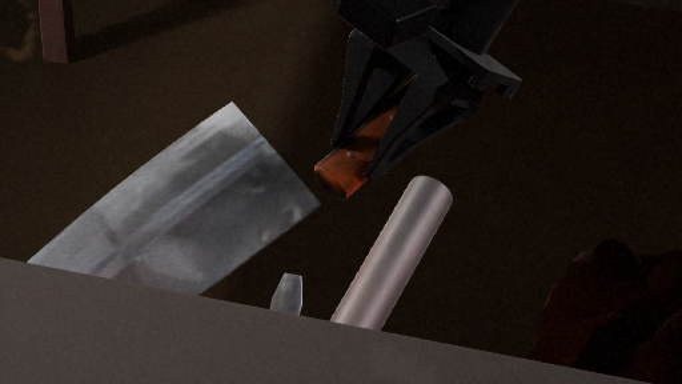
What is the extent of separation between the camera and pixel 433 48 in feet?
5.118

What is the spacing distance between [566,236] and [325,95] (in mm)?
400

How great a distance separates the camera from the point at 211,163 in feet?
5.126

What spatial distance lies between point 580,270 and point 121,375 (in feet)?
5.919

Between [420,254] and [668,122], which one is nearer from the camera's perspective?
[420,254]

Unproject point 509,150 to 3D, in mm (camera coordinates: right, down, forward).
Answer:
(210, -52, 3129)

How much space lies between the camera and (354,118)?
5.130ft

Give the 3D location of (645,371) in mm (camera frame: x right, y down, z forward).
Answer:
(302, 178, 2486)

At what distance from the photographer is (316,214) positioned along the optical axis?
9.951ft

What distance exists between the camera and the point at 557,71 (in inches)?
128.10

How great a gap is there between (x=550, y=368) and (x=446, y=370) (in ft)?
0.110

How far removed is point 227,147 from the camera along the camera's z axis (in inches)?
61.77

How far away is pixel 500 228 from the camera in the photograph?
301.4 centimetres

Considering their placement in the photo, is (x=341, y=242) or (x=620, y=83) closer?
(x=341, y=242)

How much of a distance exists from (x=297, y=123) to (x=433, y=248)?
29.1 cm

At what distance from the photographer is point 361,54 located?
1.524 meters

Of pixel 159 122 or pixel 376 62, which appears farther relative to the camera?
pixel 159 122

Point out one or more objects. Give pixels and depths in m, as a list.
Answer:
- cleaver (164, 238): 1.532 m
